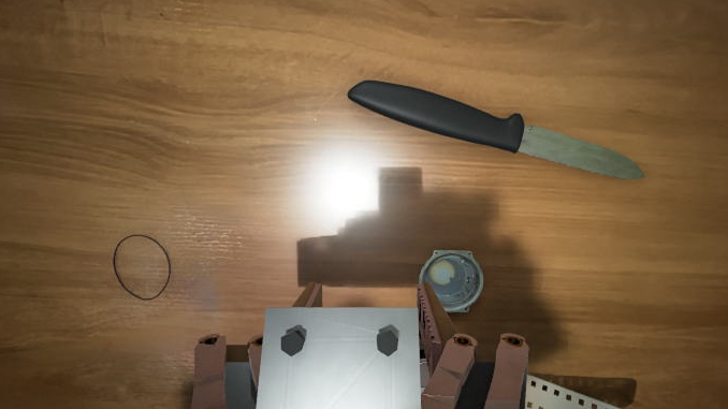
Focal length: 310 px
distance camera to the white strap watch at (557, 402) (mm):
211
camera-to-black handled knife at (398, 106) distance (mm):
187
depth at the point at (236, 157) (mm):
211
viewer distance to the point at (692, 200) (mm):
198
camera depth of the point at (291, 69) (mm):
200
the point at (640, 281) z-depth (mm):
209
